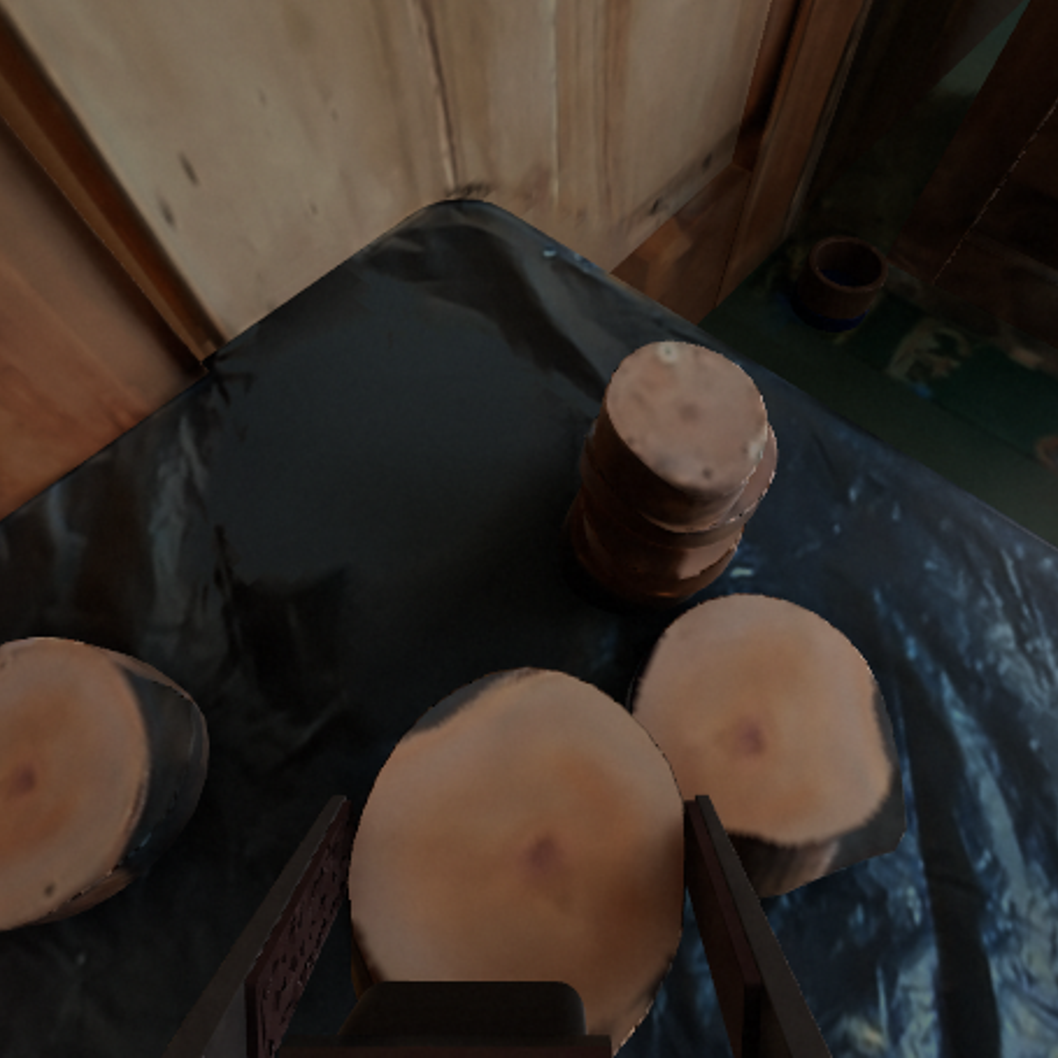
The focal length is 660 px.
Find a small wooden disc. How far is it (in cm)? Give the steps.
Location: (675, 580)
Endpoints: (586, 532), (727, 567)
Size in pixels = √((727 - 586)² + (567 - 532)²) = 145 px
Actual size ≈ 5.0 cm
Depth = focal length · actual size / size in pixels = 660 · 5.0 / 145 = 22.8 cm
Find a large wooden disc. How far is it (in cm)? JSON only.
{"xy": [84, 791], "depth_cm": 20.2}
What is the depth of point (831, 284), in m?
0.769
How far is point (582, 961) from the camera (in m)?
0.147
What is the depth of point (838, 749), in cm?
20.8
